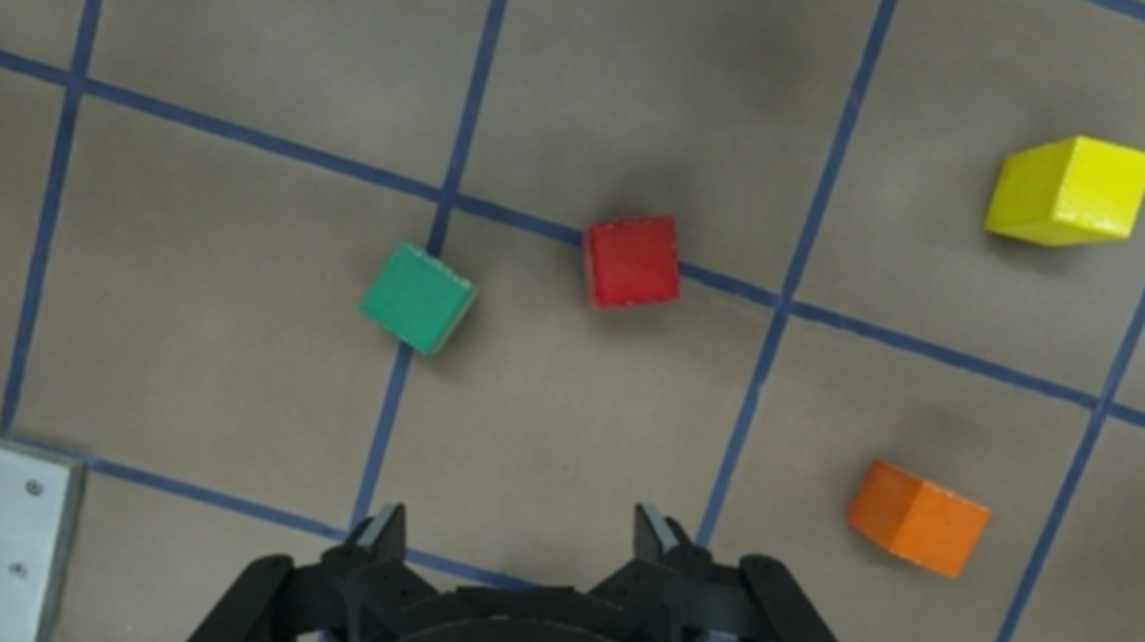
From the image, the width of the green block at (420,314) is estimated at 54 millimeters.
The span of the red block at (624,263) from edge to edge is 55 millimeters.
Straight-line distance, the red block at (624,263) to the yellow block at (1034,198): 255 millimeters.
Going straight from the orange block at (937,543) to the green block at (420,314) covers 347 millimeters.
